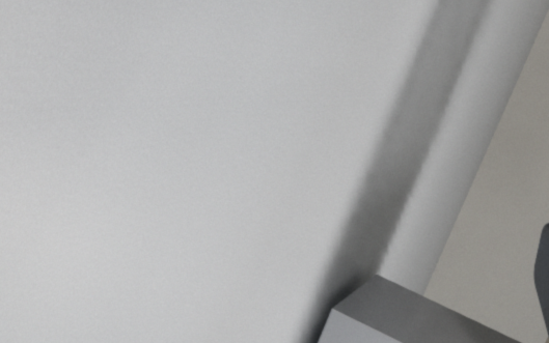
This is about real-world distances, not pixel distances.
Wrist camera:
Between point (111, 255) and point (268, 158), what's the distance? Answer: 0.58 m
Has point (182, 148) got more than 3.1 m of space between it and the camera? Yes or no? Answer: no
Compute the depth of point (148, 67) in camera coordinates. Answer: 1.28 m
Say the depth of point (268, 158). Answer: 1.94 m
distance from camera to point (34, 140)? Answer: 1.10 m
